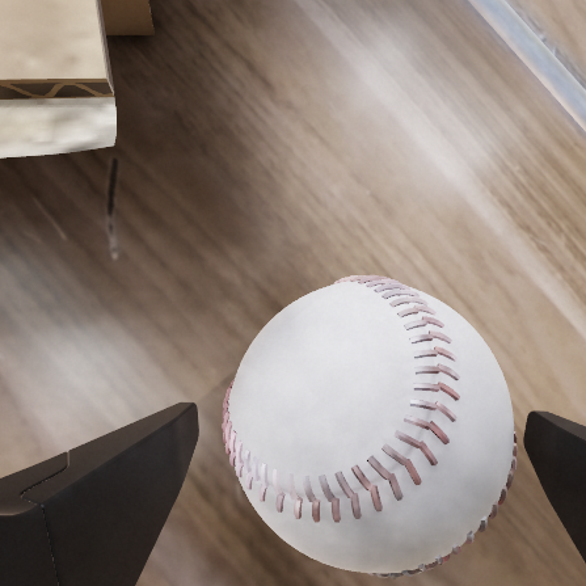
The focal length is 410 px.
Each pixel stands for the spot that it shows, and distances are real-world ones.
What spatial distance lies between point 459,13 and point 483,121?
2.23 inches

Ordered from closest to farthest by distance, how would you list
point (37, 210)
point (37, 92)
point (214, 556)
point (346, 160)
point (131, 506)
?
1. point (37, 92)
2. point (131, 506)
3. point (214, 556)
4. point (37, 210)
5. point (346, 160)

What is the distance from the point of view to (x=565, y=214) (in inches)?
7.00

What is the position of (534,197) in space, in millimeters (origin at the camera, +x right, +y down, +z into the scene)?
(108, -42, 178)

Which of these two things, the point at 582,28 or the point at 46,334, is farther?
the point at 582,28

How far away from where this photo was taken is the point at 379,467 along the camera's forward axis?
0.07 meters

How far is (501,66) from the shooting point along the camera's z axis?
194mm

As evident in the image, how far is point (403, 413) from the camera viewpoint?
7.2 cm

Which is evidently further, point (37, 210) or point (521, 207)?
point (521, 207)

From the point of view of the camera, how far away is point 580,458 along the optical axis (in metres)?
0.08

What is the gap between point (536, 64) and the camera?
0.20 metres

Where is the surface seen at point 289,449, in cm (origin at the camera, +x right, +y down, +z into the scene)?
(0.0, 3.0, 7.7)

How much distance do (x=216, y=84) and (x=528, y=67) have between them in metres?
0.15

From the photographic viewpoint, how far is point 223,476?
0.436ft

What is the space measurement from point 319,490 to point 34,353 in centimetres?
10.9

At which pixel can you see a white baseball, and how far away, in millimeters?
(378, 438), 71 millimeters

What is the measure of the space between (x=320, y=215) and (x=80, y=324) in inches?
3.68

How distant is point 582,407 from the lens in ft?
0.51
